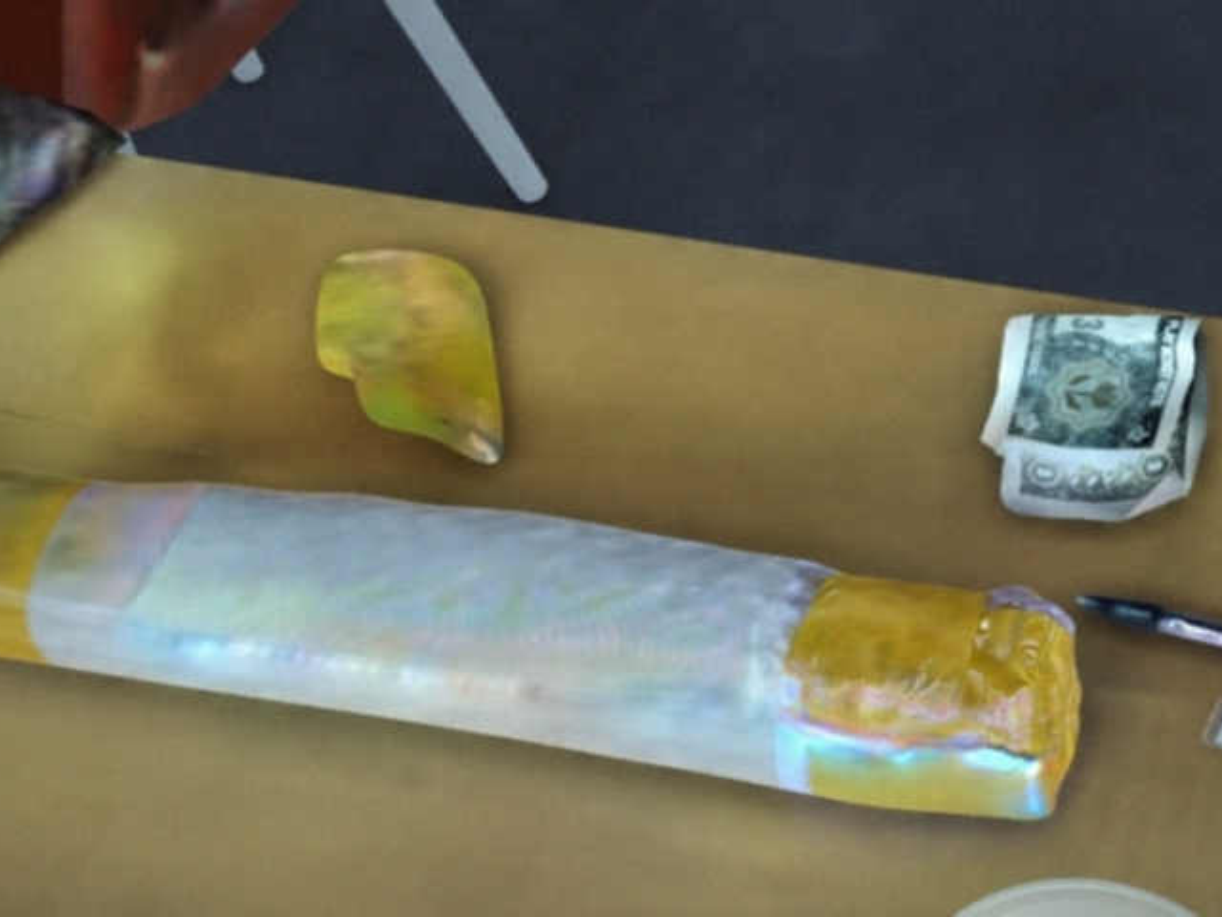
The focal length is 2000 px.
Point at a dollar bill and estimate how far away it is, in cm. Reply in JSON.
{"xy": [1091, 407], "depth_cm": 71.9}
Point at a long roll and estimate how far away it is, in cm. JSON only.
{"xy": [273, 608], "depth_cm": 66.8}
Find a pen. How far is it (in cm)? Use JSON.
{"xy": [1150, 619], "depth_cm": 66.5}
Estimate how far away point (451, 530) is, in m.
0.672
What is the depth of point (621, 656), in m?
0.630
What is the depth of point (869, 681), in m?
0.608
